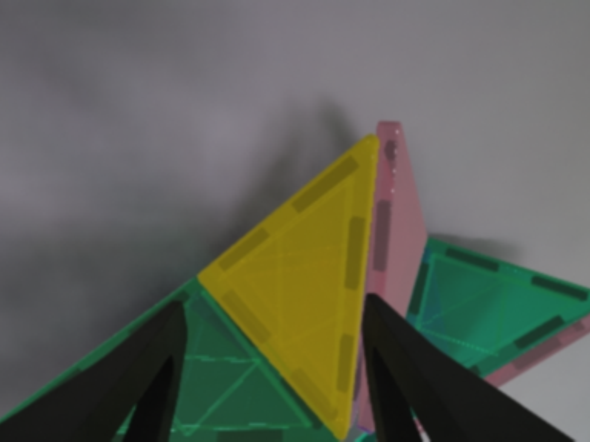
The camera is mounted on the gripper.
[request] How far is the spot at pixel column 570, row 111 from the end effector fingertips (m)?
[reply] 0.150 m
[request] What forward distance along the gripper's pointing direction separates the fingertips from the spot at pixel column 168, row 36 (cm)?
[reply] 3.2 cm
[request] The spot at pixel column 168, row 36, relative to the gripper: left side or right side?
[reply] left
